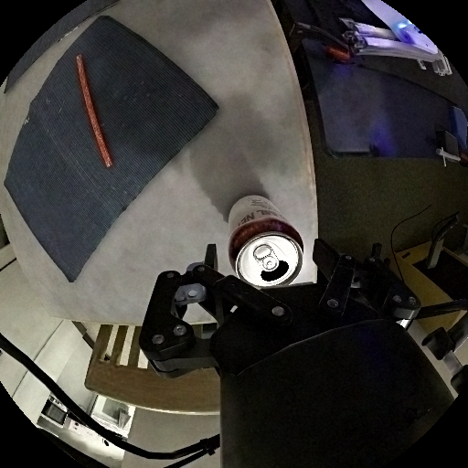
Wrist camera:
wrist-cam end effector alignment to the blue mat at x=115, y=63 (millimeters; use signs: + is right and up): [-199, 244]
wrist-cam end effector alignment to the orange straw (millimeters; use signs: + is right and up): [-246, 208]
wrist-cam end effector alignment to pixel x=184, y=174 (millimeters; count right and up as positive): [-91, 57]
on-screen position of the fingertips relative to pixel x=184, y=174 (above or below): below
